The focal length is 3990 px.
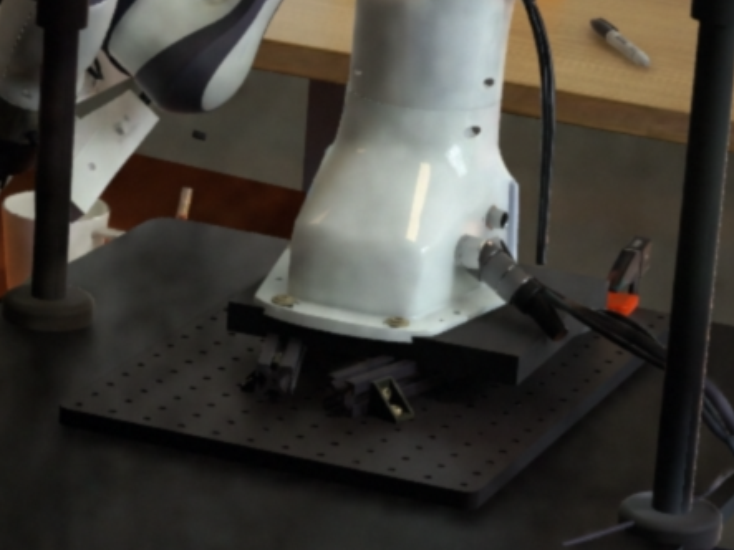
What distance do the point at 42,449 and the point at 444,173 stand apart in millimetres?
371

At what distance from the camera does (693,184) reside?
8.293 ft

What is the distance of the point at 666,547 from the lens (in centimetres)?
257.1

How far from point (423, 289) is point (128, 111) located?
0.602 m

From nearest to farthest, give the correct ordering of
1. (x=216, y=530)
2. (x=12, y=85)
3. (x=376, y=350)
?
(x=216, y=530) → (x=376, y=350) → (x=12, y=85)

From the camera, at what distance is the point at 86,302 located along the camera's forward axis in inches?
114.82

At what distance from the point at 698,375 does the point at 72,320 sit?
1.781ft

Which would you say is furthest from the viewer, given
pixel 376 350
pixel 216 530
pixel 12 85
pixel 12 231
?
pixel 12 231

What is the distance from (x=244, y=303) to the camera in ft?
9.227

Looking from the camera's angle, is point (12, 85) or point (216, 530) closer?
point (216, 530)

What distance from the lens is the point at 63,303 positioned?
2.908 m

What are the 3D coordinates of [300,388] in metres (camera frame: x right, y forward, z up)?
(-0.046, 2.779, -0.079)

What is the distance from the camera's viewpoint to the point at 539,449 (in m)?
2.722

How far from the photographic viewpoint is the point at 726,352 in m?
2.978

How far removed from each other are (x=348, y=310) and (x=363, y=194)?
0.275 ft

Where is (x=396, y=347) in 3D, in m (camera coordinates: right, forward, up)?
(0.021, 2.777, -0.050)

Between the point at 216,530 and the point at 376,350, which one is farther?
the point at 376,350

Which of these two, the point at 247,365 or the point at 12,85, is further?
the point at 12,85

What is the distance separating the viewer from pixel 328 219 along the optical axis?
280.4 centimetres

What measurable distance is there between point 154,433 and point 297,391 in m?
0.135

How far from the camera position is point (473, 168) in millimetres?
2841

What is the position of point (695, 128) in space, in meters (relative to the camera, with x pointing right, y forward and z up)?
(0.207, 2.519, 0.092)

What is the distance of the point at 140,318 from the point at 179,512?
1.319 ft
